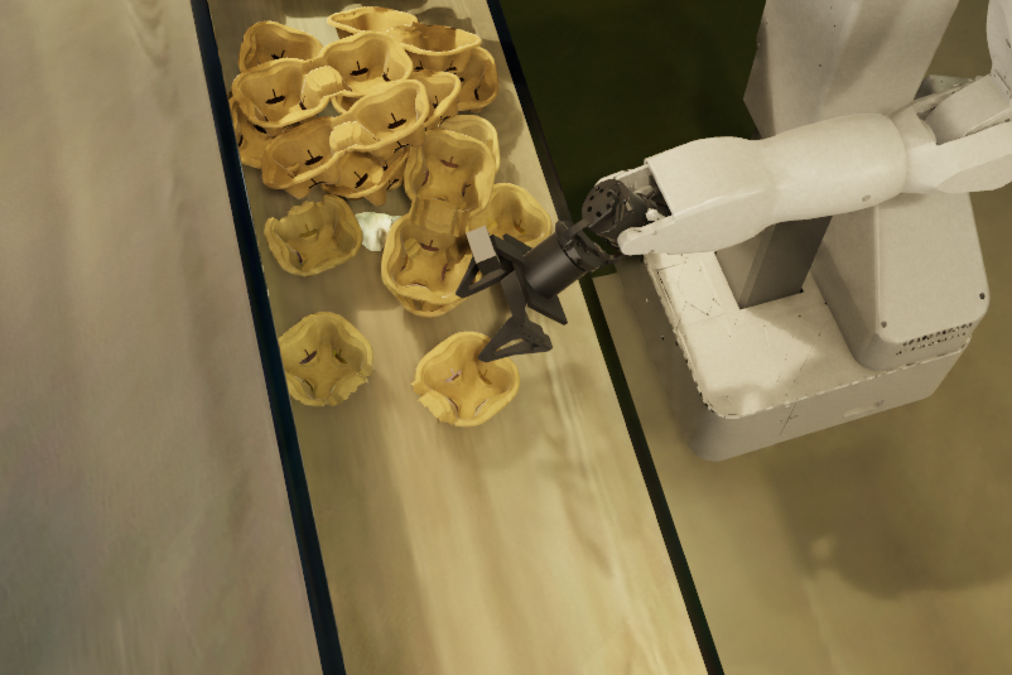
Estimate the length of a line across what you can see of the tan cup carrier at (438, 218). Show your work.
Actual size ≈ 21.7 cm
Endpoints: (417, 300), (460, 133)
Apparent size = √((460 - 417)² + (300 - 133)²) = 172 px
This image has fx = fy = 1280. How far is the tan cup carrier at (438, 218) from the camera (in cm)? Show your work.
Depth = focal length × actual size / apparent size = 1280 × 21.7 / 172 = 161.5 cm
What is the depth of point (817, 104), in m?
1.666
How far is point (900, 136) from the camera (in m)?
1.399
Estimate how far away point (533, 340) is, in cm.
138.7
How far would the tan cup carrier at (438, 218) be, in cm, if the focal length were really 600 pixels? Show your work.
Depth = focal length × actual size / apparent size = 600 × 21.7 / 172 = 75.7 cm
